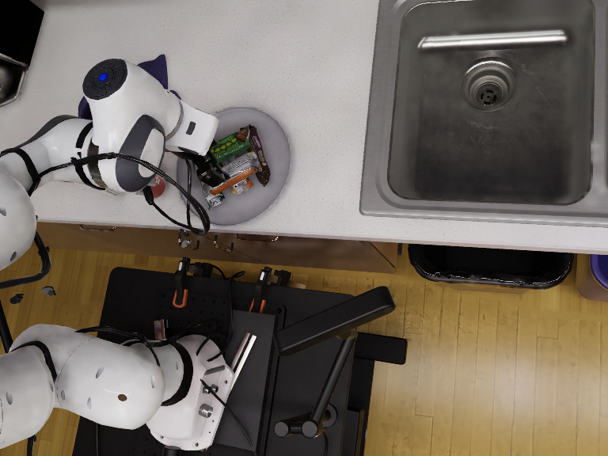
estimated 3D distance, the dark brown snack bar at (252,140) to the surface at (199,4): 40cm.
further back: the surface at (41,328) or the dark brown snack bar at (252,140): The dark brown snack bar at (252,140).
real distance the surface at (74,123) to the surface at (413,191): 69cm.
Euclidean distance the surface at (429,300) to the surface at (41,328): 129cm.
the surface at (74,123) distance from viewpoint: 81cm.
